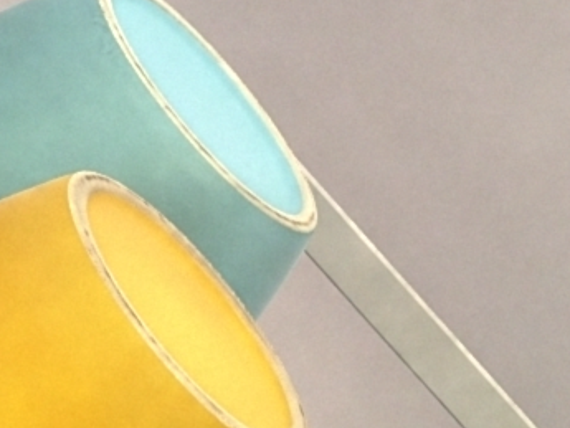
> hey which is further back, the surface at column 207, row 228 or the surface at column 430, row 217
the surface at column 430, row 217
> how far away is the surface at column 323, row 68 from the camera in this shot
(in m)
1.27m
> What's the depth to the surface at column 352, row 25? (in m)
1.27m
> Is the surface at column 182, row 171 more than 1m from where the picture was taken? Return a boolean.
false
> From this vantage point, how far off is the surface at column 390, row 167? (in m)
1.26m
